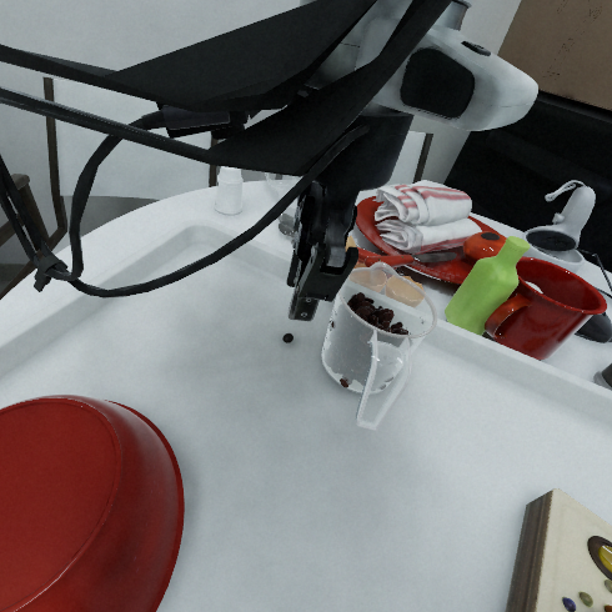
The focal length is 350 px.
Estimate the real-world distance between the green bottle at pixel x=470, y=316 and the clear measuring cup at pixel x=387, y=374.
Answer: 19.4 cm
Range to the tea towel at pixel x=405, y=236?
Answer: 51.1 cm
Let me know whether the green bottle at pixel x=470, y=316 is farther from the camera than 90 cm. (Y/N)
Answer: N
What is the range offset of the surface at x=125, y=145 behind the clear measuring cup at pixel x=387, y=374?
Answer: 60.1 cm
